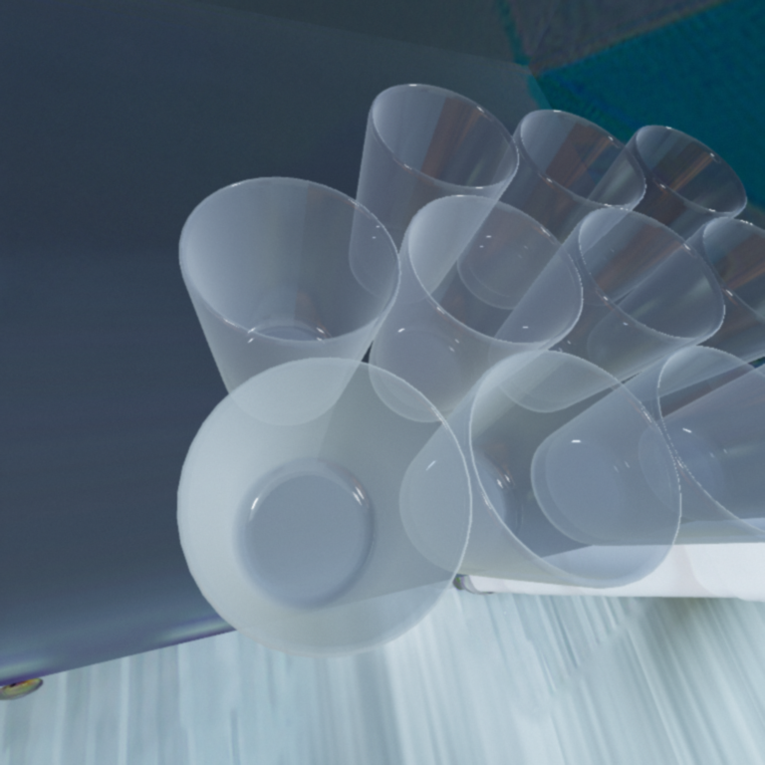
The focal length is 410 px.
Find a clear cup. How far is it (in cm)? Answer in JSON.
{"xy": [600, 449], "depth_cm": 10.9}
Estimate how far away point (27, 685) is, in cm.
30.9
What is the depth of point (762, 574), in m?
0.189
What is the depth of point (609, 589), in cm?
27.7
